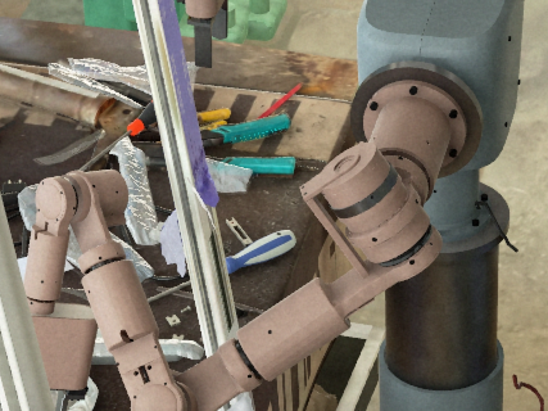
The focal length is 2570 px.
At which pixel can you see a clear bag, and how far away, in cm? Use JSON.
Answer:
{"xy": [134, 89], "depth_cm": 406.1}

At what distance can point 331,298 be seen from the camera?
120.40 inches

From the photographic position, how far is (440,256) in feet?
11.24

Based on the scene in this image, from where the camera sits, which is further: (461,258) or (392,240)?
(461,258)

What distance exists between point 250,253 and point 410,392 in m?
0.32

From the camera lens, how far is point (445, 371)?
3.56 meters

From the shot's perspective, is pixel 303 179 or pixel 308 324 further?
pixel 303 179

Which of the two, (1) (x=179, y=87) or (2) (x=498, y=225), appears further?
(2) (x=498, y=225)

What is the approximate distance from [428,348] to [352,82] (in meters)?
0.71

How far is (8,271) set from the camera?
8.552 feet

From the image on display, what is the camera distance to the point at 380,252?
3020 millimetres

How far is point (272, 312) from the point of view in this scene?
3.07 metres

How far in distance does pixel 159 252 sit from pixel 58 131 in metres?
0.37

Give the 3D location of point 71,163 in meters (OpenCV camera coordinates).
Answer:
(-0.311, -0.064, 3.945)

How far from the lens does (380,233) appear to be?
2999 mm

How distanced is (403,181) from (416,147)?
54mm

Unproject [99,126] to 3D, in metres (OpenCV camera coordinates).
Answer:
(-0.271, -0.123, 3.993)

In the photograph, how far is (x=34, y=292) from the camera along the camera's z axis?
3105 mm
